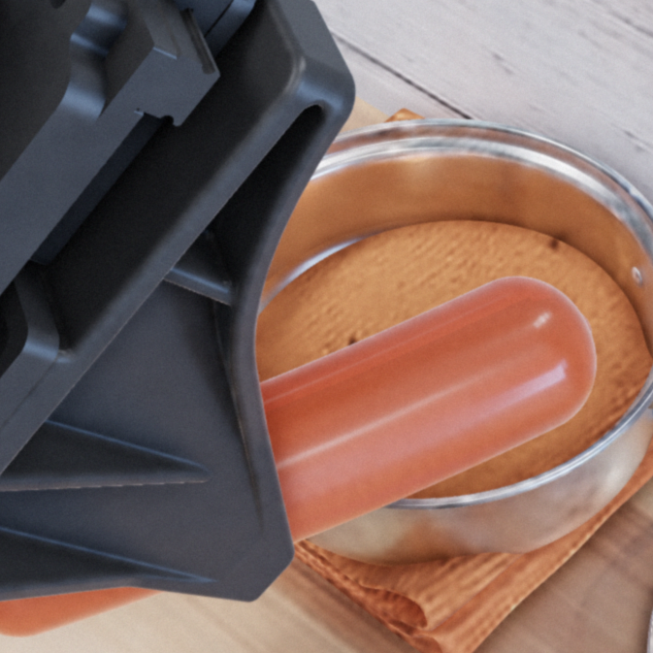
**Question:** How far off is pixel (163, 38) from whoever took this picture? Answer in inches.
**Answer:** 11.4

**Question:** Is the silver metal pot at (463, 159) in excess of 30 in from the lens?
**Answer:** No.

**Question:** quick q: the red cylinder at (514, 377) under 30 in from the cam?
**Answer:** Yes.

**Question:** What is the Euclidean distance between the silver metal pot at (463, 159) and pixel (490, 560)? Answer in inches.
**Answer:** 3.5

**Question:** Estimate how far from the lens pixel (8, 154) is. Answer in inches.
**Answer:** 11.5

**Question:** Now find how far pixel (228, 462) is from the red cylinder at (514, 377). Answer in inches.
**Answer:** 2.1

